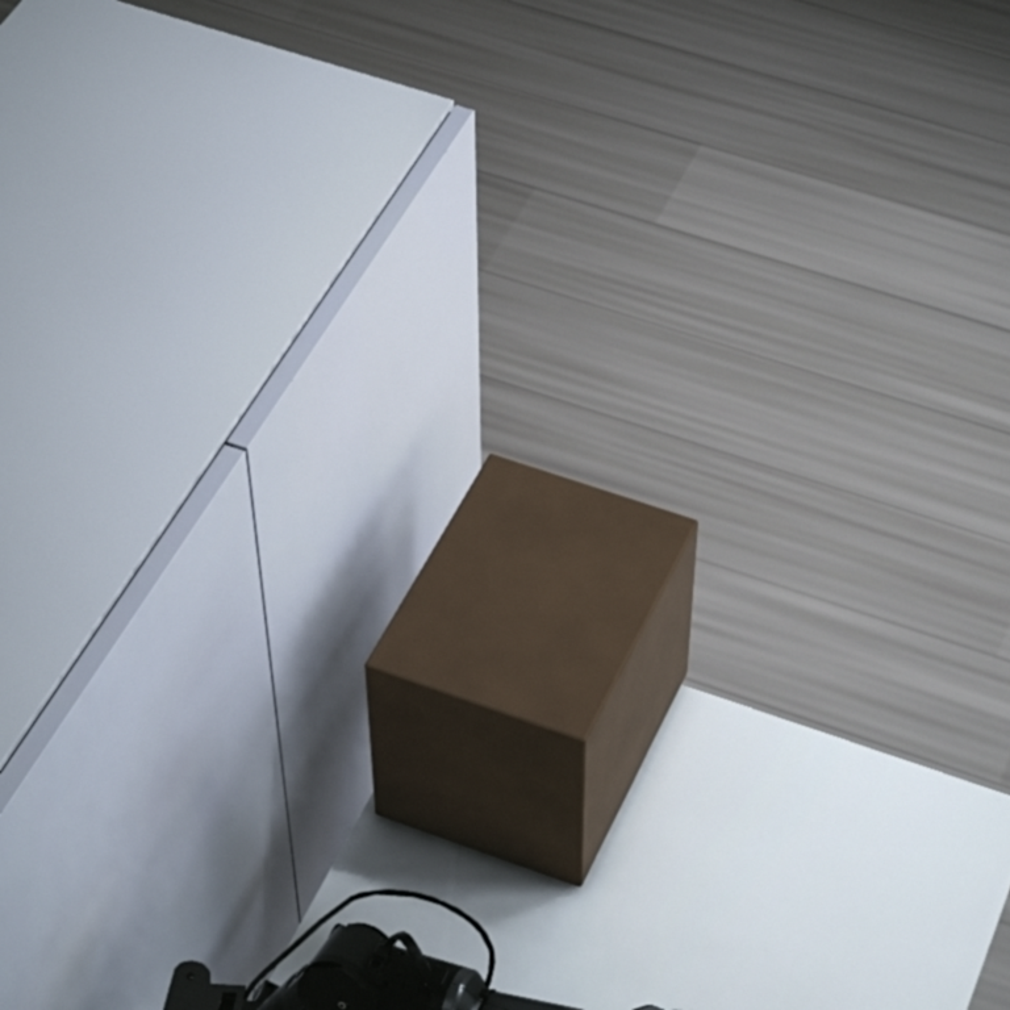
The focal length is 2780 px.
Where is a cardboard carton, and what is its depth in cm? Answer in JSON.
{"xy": [499, 696], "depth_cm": 230.1}
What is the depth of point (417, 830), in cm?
247.4
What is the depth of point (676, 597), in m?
2.446
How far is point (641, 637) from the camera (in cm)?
235.6
